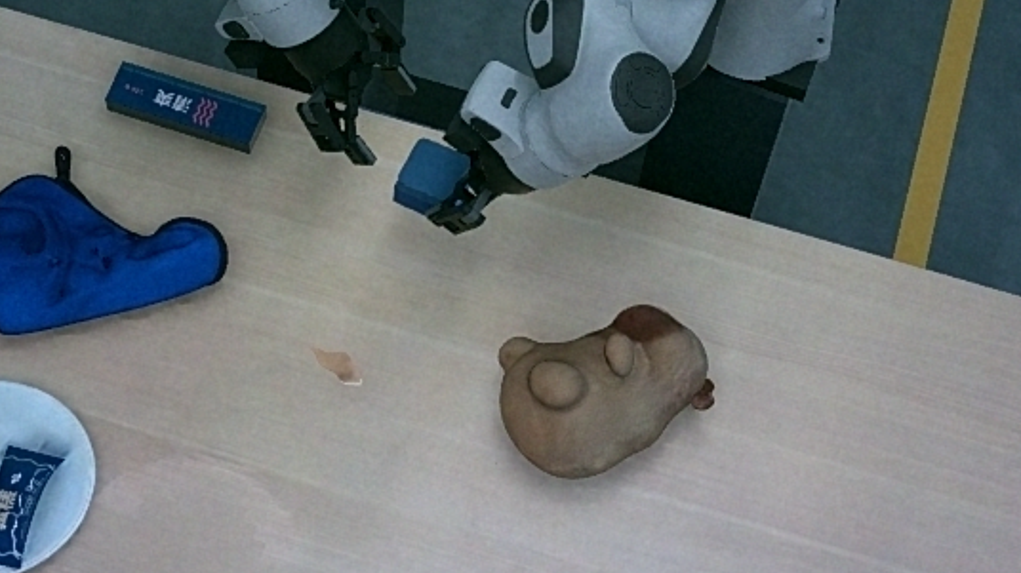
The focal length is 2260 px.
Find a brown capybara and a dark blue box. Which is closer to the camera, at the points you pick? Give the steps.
Brown capybara: at (583, 429), depth ~ 214.2 cm
Dark blue box: at (210, 120), depth ~ 237.7 cm
Comparison: 214.2 < 237.7
Closer to the camera: brown capybara
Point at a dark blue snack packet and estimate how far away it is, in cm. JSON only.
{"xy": [16, 497], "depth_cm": 212.9}
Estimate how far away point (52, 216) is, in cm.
230.4
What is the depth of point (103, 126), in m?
2.395
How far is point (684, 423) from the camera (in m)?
2.267
